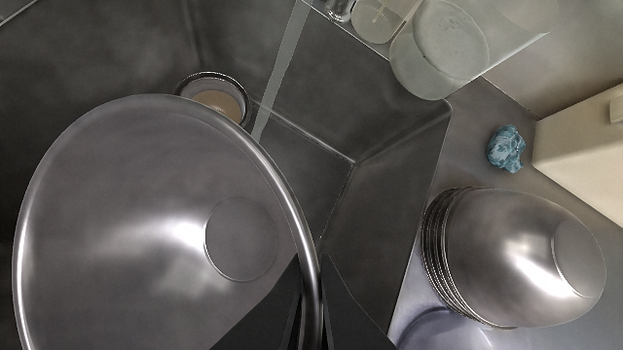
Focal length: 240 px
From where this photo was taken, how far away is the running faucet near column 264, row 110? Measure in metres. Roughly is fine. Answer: 0.30 m
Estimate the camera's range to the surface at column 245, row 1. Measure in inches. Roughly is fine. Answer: 16 in
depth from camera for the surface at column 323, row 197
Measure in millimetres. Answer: 642 mm
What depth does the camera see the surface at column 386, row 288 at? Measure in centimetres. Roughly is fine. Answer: 31 cm
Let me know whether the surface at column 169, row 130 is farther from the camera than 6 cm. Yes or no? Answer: yes
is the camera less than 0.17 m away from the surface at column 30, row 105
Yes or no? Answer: no
